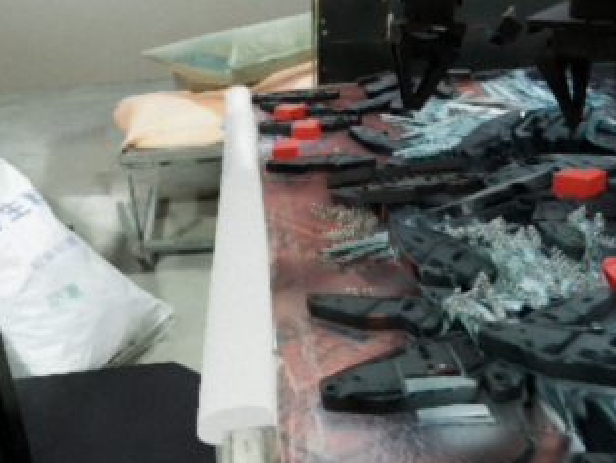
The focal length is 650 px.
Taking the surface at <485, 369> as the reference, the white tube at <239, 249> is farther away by 14.9 cm.
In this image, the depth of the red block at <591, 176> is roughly 58.8 cm.
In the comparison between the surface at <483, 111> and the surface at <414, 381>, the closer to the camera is the surface at <414, 381>.
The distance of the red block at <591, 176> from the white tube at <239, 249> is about 31.1 cm.
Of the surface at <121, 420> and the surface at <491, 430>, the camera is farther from the surface at <121, 420>.
